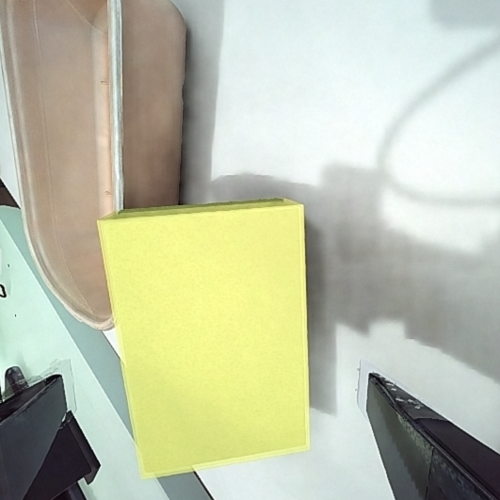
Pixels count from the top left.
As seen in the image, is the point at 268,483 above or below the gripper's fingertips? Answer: below
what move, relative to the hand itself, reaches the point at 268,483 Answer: right by 2.3 centimeters, down by 12.0 centimeters, forward by 7.4 centimeters
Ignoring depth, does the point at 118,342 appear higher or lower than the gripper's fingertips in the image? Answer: higher
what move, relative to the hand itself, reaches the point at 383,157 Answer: right by 5.7 centimeters, up by 6.8 centimeters, forward by 3.7 centimeters
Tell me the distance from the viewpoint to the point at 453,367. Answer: 11.6 centimeters
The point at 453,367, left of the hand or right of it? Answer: right
